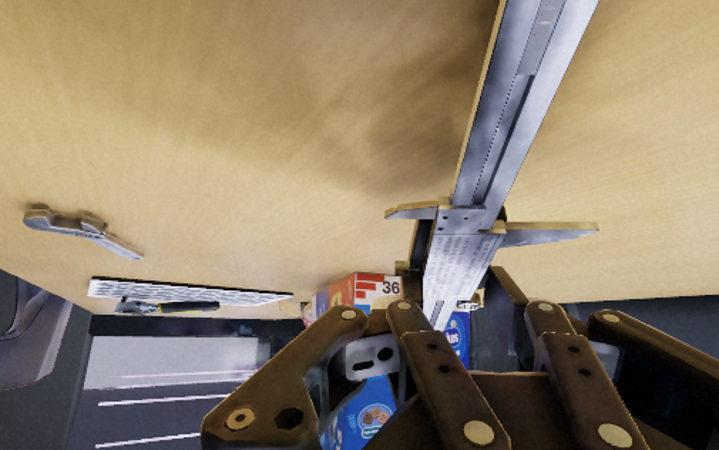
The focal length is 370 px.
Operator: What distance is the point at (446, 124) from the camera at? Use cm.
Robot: 12.7
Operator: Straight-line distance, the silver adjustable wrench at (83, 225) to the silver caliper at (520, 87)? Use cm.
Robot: 26.0
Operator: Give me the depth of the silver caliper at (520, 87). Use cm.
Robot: 7.8
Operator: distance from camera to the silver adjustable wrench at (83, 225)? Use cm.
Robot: 23.9
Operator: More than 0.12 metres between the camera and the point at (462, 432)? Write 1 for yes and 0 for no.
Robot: 0
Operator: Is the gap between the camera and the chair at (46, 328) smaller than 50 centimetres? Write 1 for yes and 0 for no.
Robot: 0
